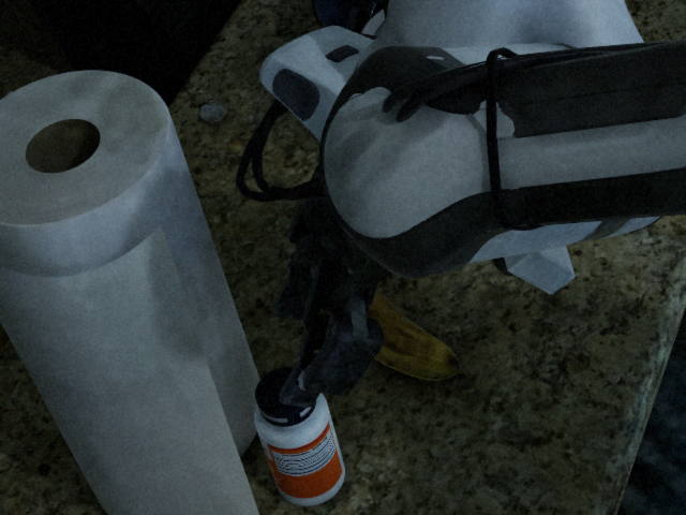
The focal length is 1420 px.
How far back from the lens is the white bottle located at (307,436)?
930 millimetres.
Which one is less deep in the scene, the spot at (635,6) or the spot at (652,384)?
The spot at (652,384).
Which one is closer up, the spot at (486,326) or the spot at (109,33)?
The spot at (486,326).
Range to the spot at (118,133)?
854 millimetres.
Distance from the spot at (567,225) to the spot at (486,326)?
446 millimetres.
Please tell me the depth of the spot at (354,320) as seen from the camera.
790 millimetres.
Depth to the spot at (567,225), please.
630 millimetres.
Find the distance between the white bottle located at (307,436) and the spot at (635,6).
573 millimetres.
